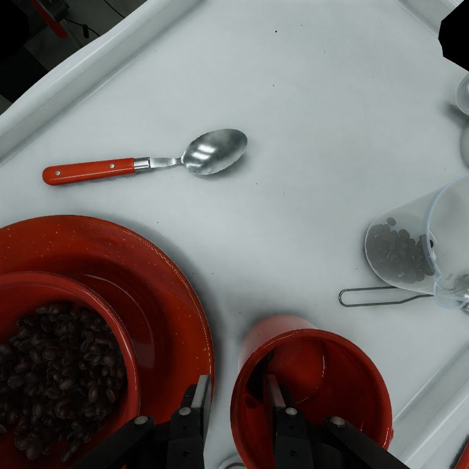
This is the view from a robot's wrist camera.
1. Work out whether, in its camera frame, the gripper shifts up or down to point straight at the spoon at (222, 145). Answer in a sentence.
Move the hand up.
2. Is the spoon left or right of the robot hand? Tell me briefly.
Left, I think.
3. Check the wrist cam and decide if the hand goes up or down to aim at the spot at (250, 151). Tell me briefly.
Up in the wrist-cam view.
4. how far forward along the gripper's pointing direction is the spoon relative to the finger tips
I need it in m. No need to be exact. Answer in a sentence.
I'd say 0.06 metres.
5. Which way and how far, on each of its three axes, should the hand travel to reach the spot at (336, 319) in m? No need to be exact. Reply in plain English.
Should be 0.09 metres to the right, 0.03 metres up and 0.06 metres forward.
6. Please say distance from gripper finger tip until the spot at (181, 396). I need it in m. No need to be exact. Tell me briefly.
0.07 metres in a straight line.
7. How far forward is the spot at (250, 151), measured from the fingertips along where the gripper points in m? No need to be exact. Tell me briefly.
0.07 metres forward.
